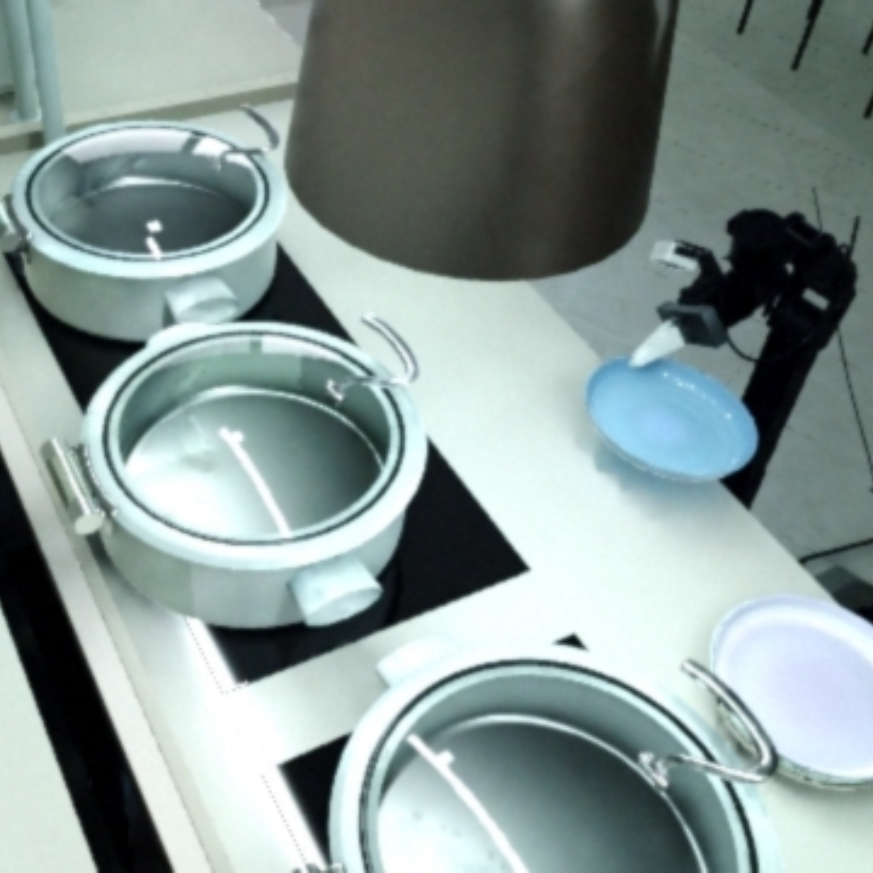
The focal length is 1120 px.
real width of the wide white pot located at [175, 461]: 0.35 m
